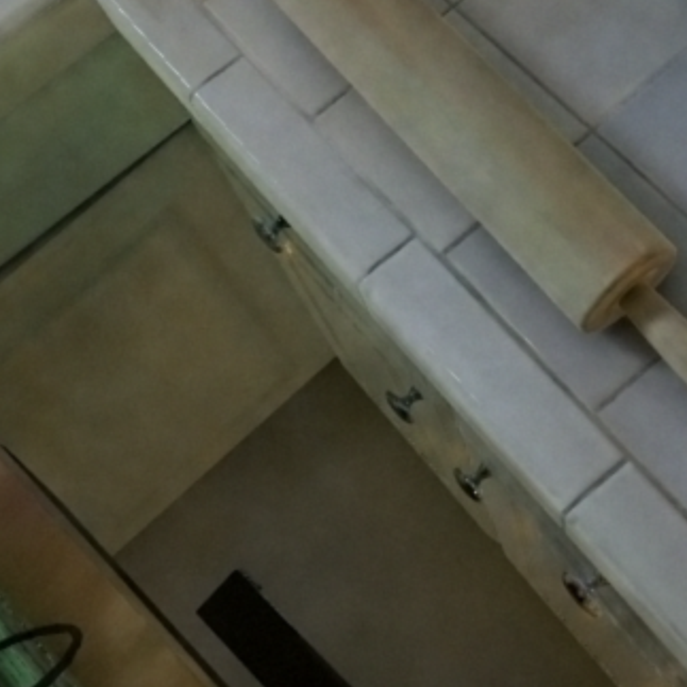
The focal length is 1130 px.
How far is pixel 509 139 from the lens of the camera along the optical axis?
53.0 cm

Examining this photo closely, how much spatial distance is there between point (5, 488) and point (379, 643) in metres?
0.825

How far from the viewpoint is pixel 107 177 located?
86.7 centimetres

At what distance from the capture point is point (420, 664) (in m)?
1.407

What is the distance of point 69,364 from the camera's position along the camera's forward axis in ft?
3.342

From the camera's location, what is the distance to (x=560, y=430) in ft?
1.774

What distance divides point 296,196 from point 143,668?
0.907 feet

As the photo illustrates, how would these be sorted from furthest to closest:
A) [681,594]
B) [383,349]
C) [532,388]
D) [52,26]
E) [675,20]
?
[383,349]
[52,26]
[675,20]
[532,388]
[681,594]

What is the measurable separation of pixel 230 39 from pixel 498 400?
0.877 feet

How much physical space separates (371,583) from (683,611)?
0.969m

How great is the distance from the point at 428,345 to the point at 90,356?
1.779 feet

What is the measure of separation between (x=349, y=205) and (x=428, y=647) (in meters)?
0.932

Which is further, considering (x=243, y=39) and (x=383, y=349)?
(x=383, y=349)

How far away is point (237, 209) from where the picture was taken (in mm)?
1022

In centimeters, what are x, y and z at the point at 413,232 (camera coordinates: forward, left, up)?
(58.8, -3.7, 5.8)

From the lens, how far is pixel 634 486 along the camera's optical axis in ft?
1.727

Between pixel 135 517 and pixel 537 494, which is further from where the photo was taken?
pixel 135 517

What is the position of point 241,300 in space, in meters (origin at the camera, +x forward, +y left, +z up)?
(1.164, 0.105, 0.044)

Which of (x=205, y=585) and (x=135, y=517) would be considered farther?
(x=205, y=585)

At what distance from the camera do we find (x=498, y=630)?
4.600 feet

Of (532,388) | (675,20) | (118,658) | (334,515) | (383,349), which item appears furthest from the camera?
(334,515)

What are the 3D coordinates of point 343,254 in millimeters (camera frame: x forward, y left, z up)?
(590, 0, 47)

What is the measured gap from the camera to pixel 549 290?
20.78 inches
